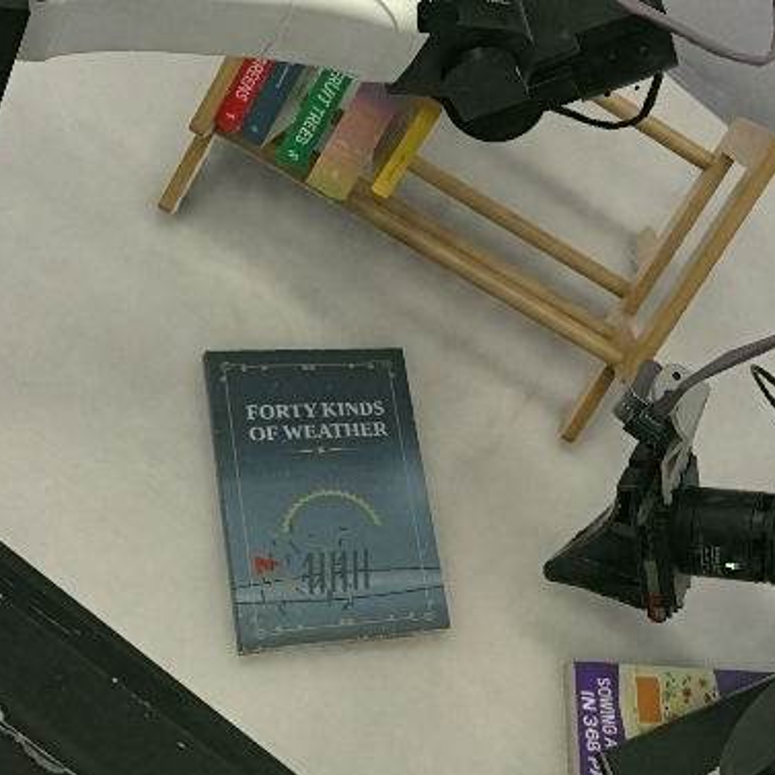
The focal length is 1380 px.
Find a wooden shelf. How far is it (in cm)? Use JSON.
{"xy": [650, 253], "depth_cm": 108.5}
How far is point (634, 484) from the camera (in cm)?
84.5
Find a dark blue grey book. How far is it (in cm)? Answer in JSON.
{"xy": [299, 447], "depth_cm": 95.8}
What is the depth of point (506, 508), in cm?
102.2
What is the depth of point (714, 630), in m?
1.05
